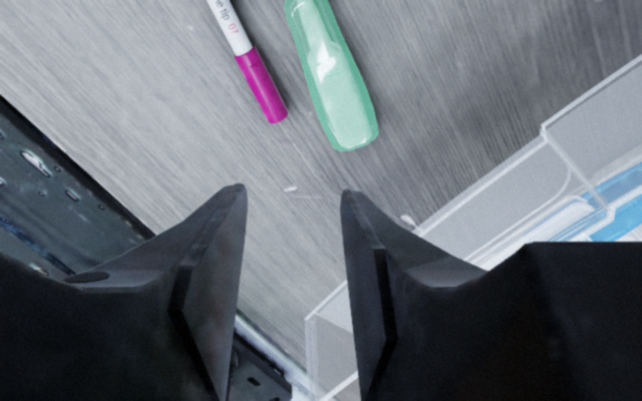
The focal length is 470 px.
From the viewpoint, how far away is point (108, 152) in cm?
27.6

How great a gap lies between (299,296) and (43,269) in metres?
0.18

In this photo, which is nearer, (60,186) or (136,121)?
(136,121)

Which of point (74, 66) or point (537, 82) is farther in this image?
point (537, 82)

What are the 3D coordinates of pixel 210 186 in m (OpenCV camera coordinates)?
(-0.069, -0.008, 0.295)

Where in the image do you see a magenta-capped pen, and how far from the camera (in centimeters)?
[238,38], 22.8 centimeters

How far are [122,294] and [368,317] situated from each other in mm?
59

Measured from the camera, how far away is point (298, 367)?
42.9 centimetres

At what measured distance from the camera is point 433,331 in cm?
6.2

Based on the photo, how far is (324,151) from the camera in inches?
11.21

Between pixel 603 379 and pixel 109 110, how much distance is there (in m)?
0.27

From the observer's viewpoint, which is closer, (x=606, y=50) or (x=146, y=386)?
(x=146, y=386)

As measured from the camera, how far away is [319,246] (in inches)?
13.14

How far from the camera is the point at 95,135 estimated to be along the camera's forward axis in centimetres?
26.8

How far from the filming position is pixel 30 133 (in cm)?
26.1

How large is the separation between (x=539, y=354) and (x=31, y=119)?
0.29m

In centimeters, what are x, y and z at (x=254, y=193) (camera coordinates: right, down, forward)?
(-4.2, -0.4, 30.1)

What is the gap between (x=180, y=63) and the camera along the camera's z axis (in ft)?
0.80
